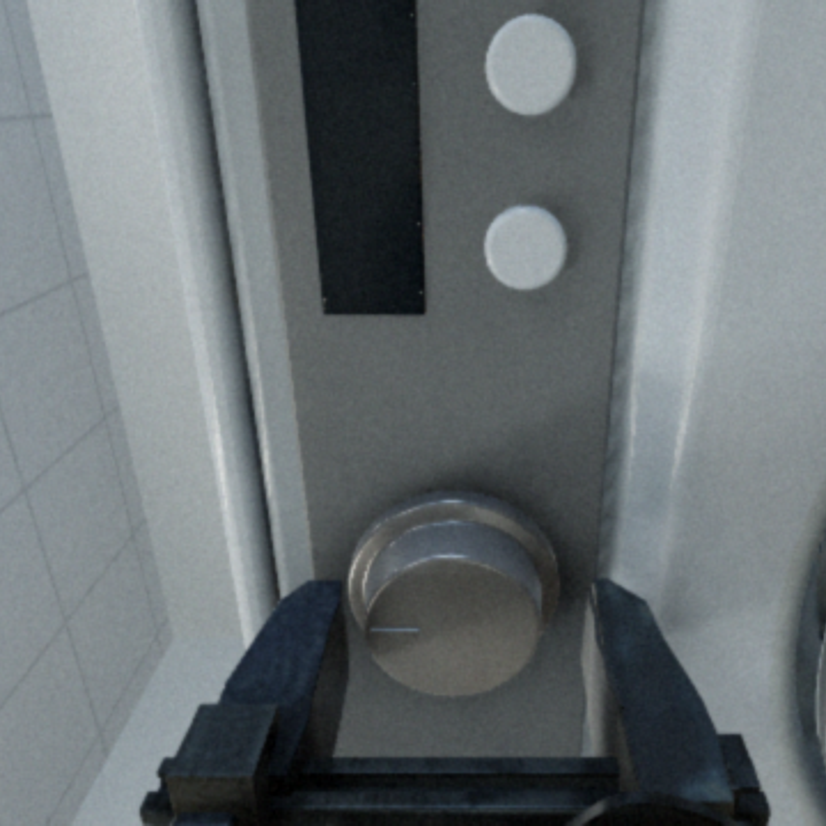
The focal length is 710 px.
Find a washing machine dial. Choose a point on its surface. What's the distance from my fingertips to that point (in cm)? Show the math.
Where the fingertips would meet: pixel (466, 623), depth ~ 15.6 cm
Washing machine dial: pixel (421, 604), depth ~ 15.0 cm
Ahead = object depth - fingertip depth = 15.0 - 15.6 = -0.6 cm
Right of the fingertips ~ -1.0 cm
Down from the fingertips ~ -0.6 cm
Distance = sqrt(ahead**2 + right**2 + down**2) = sqrt((-0.6)**2 + (-1.0)**2 + (-0.6)**2) = 1.3 cm
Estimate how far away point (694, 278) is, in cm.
12.9
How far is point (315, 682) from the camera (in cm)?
12.5
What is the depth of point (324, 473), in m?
0.158
